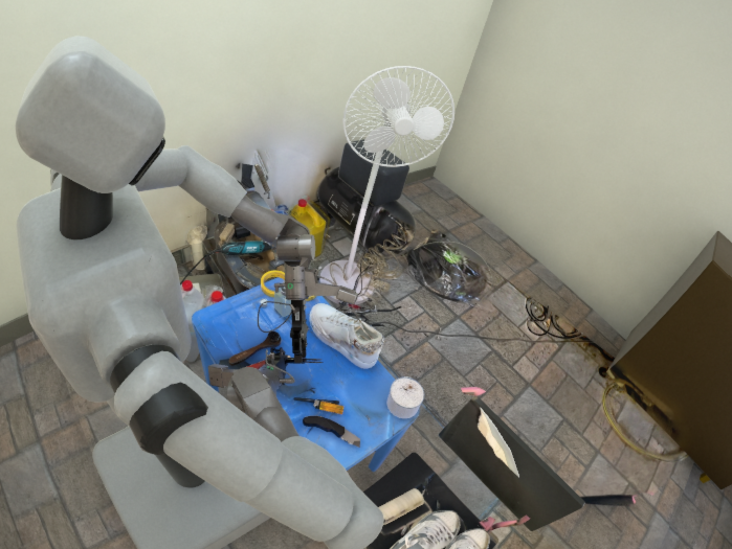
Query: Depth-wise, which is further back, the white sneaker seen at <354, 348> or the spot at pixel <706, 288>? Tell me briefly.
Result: Farther: the spot at pixel <706, 288>
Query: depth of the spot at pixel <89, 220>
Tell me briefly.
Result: Depth: 0.400 m.
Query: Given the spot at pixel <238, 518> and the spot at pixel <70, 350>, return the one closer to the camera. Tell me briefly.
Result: The spot at pixel <70, 350>, I think.
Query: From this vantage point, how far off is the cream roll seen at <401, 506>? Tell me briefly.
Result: Approximately 1.043 m.
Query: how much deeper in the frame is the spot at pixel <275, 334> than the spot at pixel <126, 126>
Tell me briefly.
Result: About 0.859 m.
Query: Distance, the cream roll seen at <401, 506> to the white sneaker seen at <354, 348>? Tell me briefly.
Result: Just about 0.485 m.
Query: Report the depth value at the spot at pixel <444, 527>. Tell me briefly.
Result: The depth is 1.011 m.
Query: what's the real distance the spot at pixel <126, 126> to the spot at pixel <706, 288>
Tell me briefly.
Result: Roughly 2.012 m.
